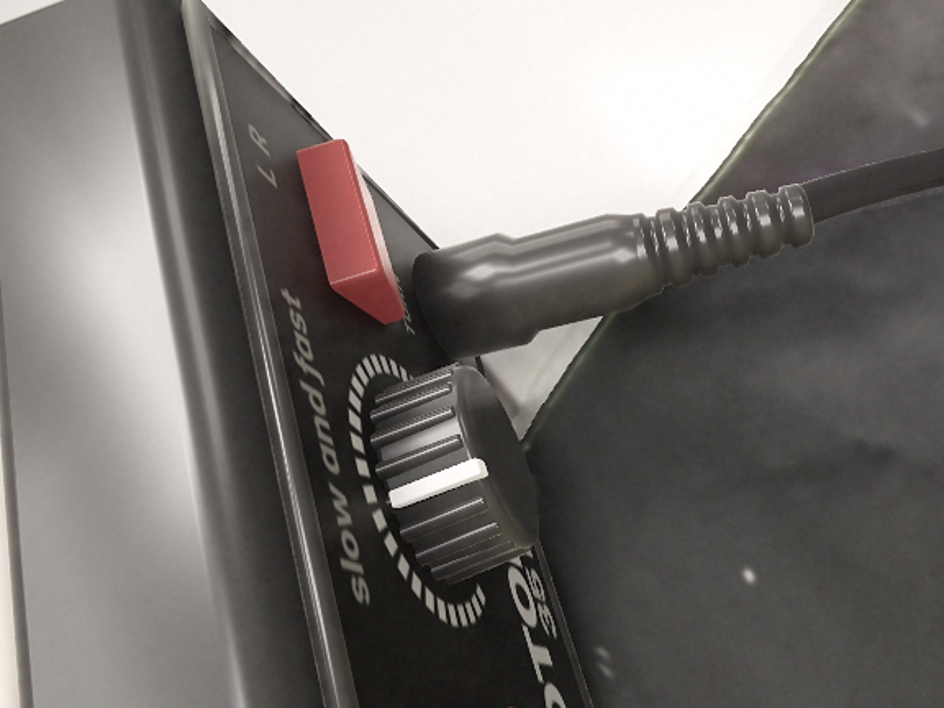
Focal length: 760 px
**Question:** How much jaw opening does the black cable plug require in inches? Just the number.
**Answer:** 0.5

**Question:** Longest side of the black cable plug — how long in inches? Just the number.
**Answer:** 2.1

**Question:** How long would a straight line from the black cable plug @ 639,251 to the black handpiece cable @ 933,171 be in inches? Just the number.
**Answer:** 1.7

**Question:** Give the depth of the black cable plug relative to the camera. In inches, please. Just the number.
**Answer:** 4.0

